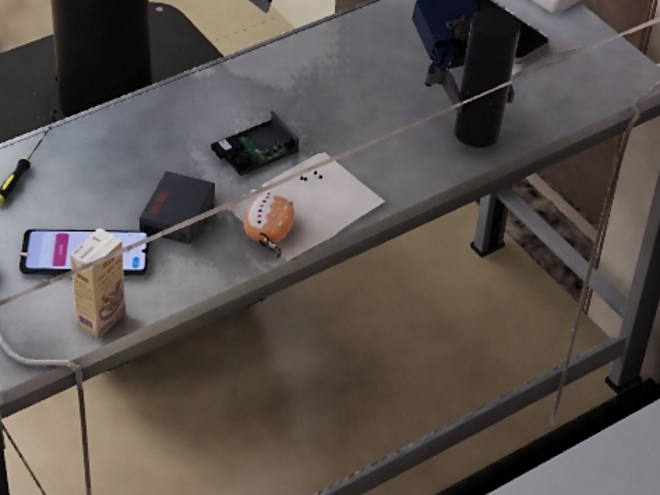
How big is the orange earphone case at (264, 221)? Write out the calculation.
Actual span ≈ 6.0 cm
Edges: (245, 215), (288, 230)
Apparent span = √((288 − 245)² + (230 − 215)²) = 46 px
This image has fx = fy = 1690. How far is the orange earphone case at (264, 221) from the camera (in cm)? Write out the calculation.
Distance from the camera = focal length × actual span ÷ apparent span = 1690 × 6.0 ÷ 46 = 220.4 cm
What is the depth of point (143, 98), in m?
2.42
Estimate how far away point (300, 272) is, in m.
2.22
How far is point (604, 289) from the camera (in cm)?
291.3
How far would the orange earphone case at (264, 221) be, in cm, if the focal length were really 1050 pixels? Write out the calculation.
Distance from the camera = focal length × actual span ÷ apparent span = 1050 × 6.0 ÷ 46 = 137.0 cm
